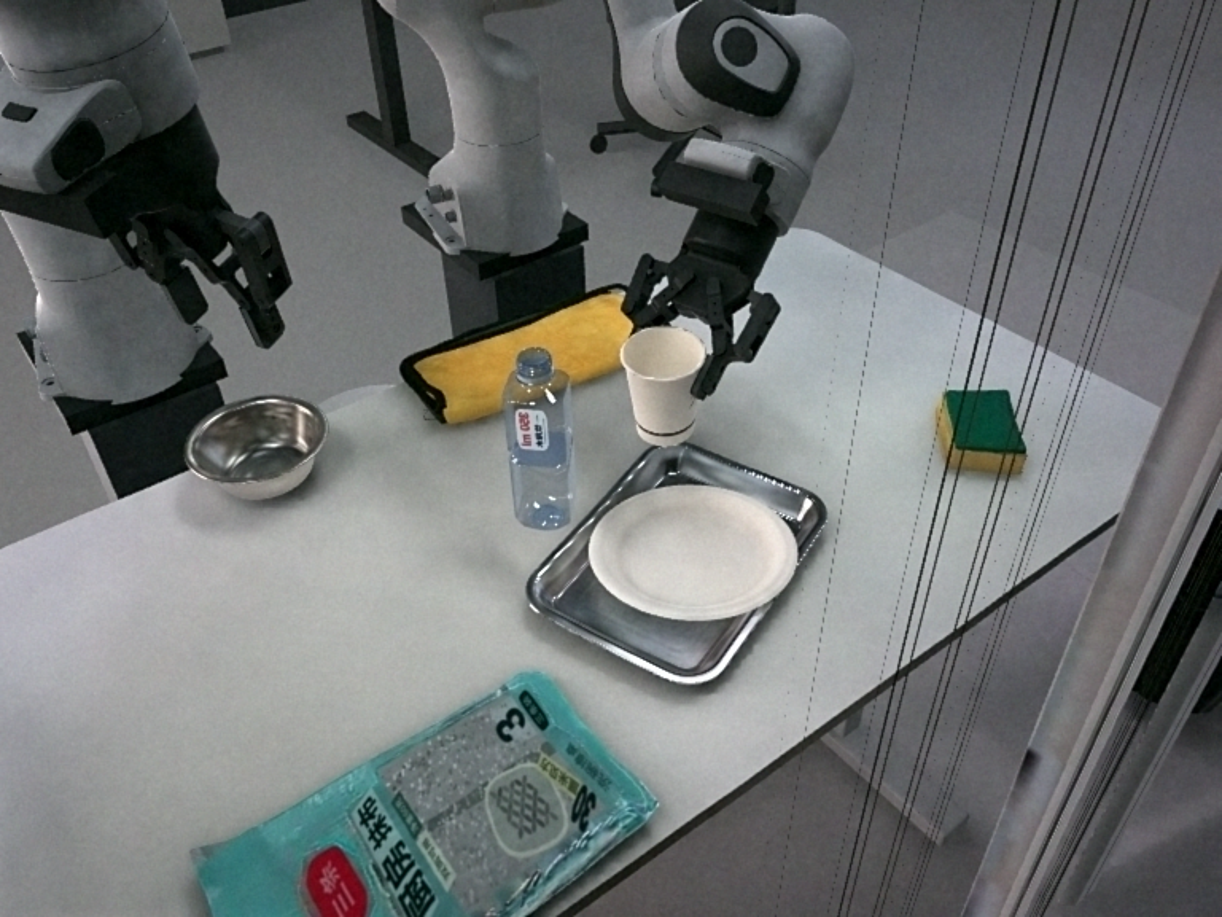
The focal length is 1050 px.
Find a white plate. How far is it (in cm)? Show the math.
Position in the image: (692, 529)
Edge pixels: (588, 553), (797, 553)
Apparent size = 797 − 588 = 209 px
True size ≈ 18.1 cm
Depth = focal length × true size ÷ apparent size = 1050 × 18.1 ÷ 209 = 90.9 cm
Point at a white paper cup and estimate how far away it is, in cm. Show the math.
Position in the image: (657, 400)
Edge pixels: (663, 326), (663, 445)
Apparent size = 445 − 326 = 119 px
True size ≈ 10.6 cm
Depth = focal length × true size ÷ apparent size = 1050 × 10.6 ÷ 119 = 93.5 cm
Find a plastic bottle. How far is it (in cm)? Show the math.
Position in the image: (544, 433)
Edge pixels: (506, 440), (572, 436)
Apparent size = √((572 − 506)² + (440 − 436)²) = 66 px
True size ≈ 5.8 cm
Depth = focal length × true size ÷ apparent size = 1050 × 5.8 ÷ 66 = 92.3 cm
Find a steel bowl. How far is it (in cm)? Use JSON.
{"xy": [247, 462], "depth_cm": 105.4}
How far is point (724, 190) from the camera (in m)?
0.86
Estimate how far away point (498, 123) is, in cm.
123.7
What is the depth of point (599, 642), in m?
0.84
